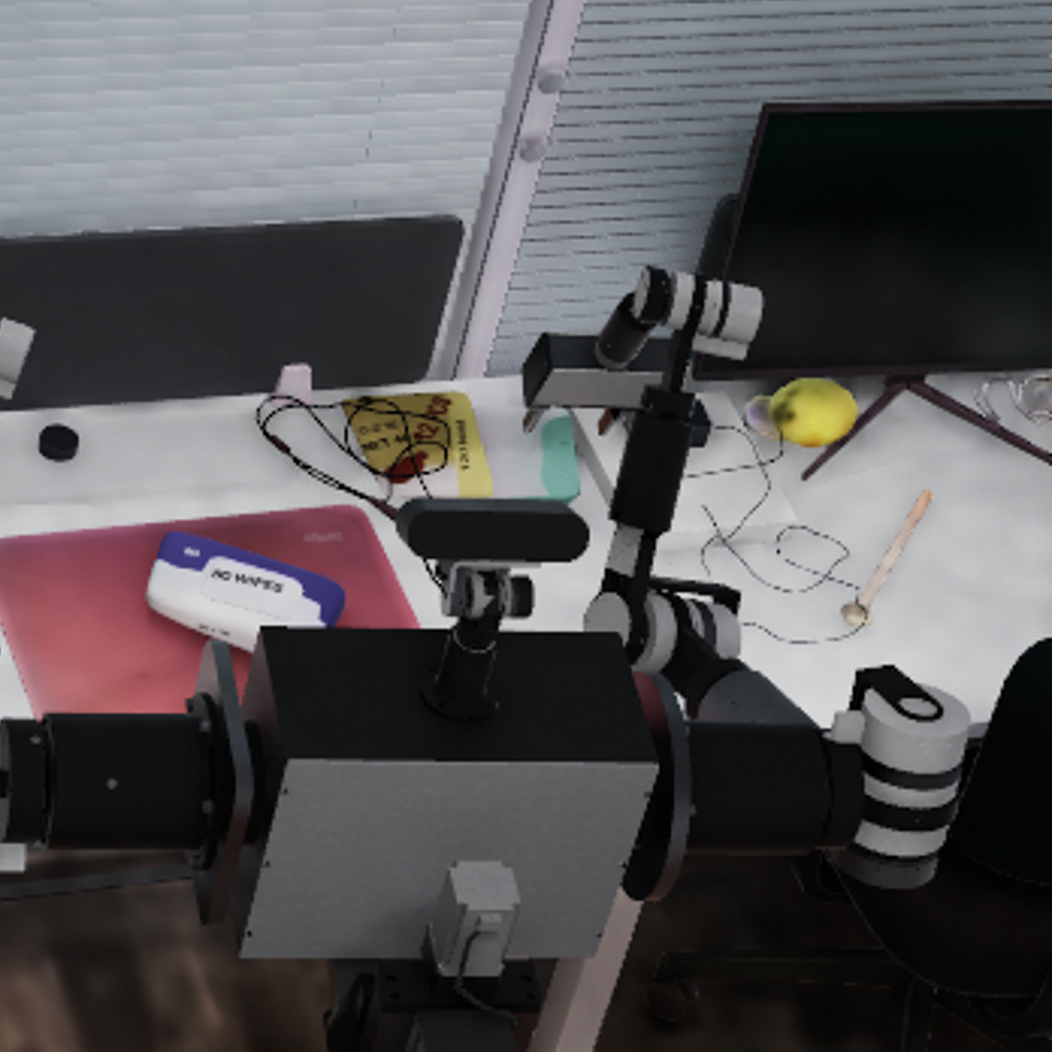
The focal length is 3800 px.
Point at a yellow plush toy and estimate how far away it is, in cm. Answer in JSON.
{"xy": [805, 412], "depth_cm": 432.4}
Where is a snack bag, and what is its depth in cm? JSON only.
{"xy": [473, 476], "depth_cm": 419.1}
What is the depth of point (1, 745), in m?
3.275
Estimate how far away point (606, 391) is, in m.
3.855
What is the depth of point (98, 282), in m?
4.065
